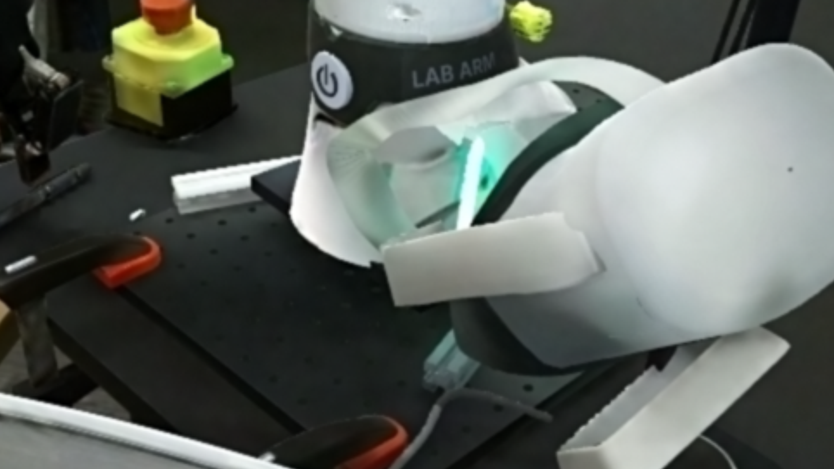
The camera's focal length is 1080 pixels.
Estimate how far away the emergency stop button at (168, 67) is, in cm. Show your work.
Physical size ≈ 9.8 cm
Edge pixels: (103, 67), (230, 67)
Size in the image = 230 − 103 = 127 px
Depth = focal length × physical size / size in the image = 1080 × 9.8 / 127 = 83.3 cm
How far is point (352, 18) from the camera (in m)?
0.587
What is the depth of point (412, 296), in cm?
48.4
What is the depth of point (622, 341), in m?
0.426
